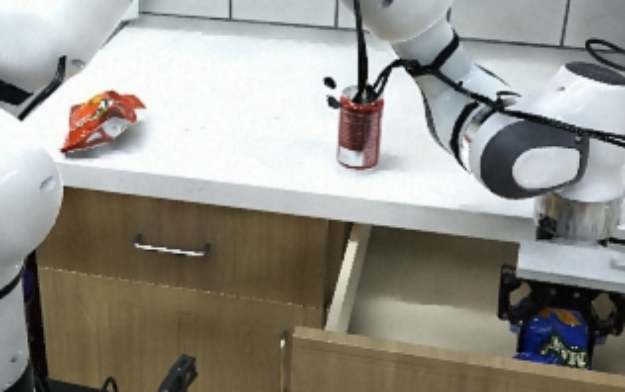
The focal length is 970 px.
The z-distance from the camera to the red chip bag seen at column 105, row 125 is 1.28 metres.
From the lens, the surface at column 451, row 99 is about 1.05 metres away.
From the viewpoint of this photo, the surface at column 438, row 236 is 1.48 metres away.
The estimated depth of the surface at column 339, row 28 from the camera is 1.79 metres.
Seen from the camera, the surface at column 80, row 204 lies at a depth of 1.35 metres.
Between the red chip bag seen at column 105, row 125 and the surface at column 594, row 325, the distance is 0.66 metres.
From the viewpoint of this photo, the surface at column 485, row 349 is 1.24 metres away.
